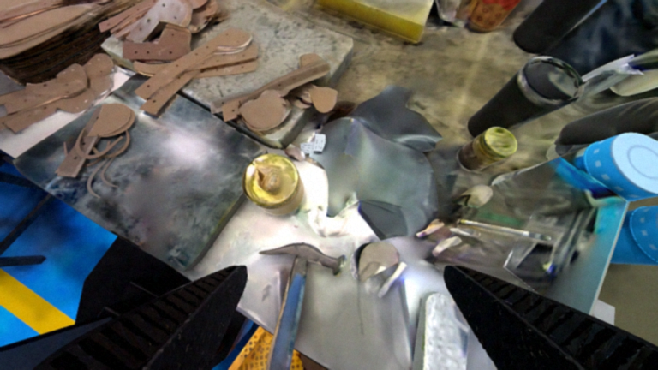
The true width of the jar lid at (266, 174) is 8.5 cm.
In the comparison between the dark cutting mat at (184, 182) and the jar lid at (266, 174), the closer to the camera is the jar lid.
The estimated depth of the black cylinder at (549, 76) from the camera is 31.5 cm.
